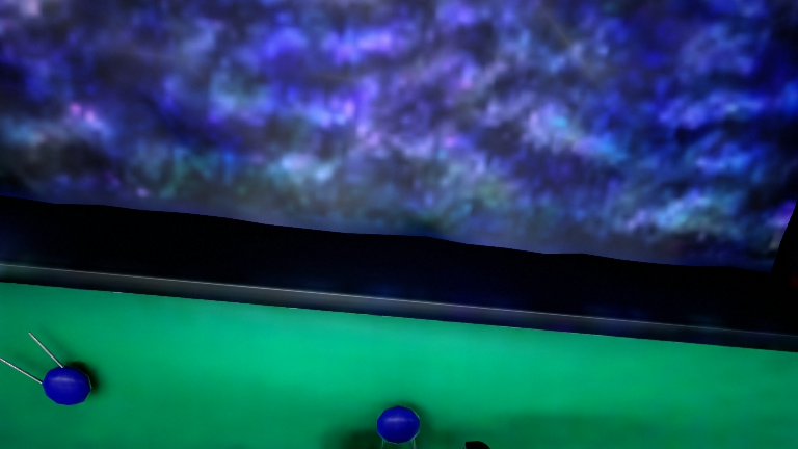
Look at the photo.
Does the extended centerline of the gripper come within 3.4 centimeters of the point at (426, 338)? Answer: yep
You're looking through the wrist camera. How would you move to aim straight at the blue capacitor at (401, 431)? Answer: 0.3 centimeters to the right and 0.5 centimeters up
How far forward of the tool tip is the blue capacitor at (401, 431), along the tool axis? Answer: about 0.5 centimeters
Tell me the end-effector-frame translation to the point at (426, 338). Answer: 0.6 centimeters to the right, 2.0 centimeters up and 0.9 centimeters forward
